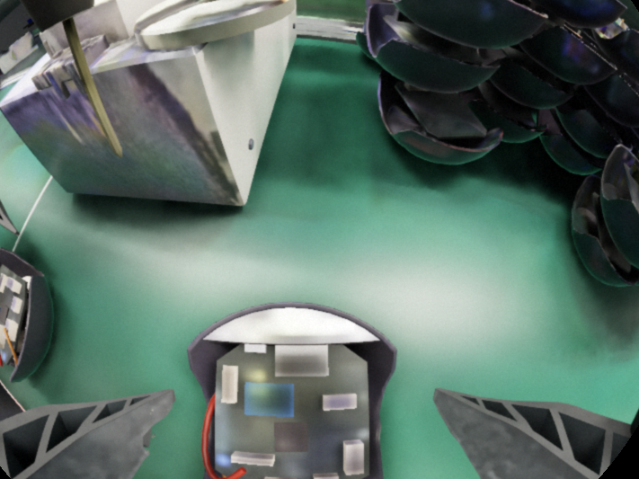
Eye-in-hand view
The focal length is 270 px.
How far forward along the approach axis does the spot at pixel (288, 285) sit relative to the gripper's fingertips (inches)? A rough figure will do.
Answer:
Estimated 2 inches.
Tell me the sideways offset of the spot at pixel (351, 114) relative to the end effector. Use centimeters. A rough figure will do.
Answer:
Close to 3 centimeters to the right.
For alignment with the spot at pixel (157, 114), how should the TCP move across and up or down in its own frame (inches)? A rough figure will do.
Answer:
Move 2 inches to the left and 4 inches up.
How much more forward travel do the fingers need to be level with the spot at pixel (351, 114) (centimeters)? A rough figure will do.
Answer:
Approximately 9 centimeters.
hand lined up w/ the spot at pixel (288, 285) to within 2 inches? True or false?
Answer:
True
